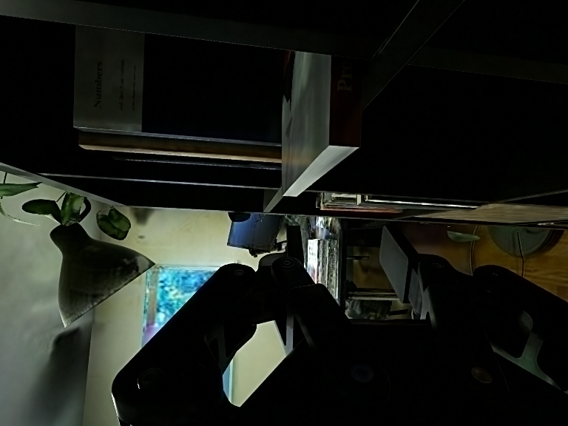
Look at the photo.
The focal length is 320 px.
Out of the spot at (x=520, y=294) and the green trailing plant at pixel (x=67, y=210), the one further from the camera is the green trailing plant at pixel (x=67, y=210).
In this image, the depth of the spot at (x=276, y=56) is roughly 36 centimetres.
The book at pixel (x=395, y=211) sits 80 centimetres from the camera.
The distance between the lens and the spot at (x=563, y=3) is 15 centimetres.
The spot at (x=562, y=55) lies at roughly 14 centimetres from the camera.
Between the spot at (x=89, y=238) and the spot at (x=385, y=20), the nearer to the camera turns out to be the spot at (x=385, y=20).
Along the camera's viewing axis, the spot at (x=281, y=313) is 12 centimetres out.
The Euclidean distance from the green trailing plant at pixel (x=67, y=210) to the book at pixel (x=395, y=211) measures 79 centimetres.
